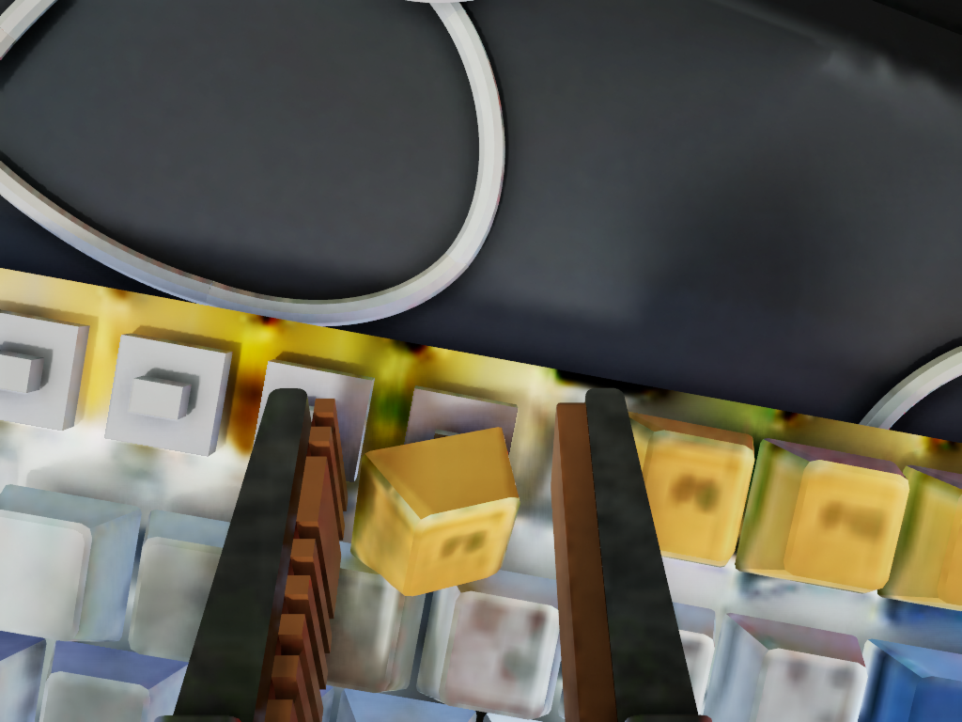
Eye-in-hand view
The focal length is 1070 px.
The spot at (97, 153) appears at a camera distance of 6.1 inches.
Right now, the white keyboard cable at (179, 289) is 2.2 inches from the gripper tips.
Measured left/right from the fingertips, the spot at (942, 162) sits 2.9 inches to the right.
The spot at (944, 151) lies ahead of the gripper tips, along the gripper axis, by 2.3 inches.
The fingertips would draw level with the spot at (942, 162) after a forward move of 2.3 inches.
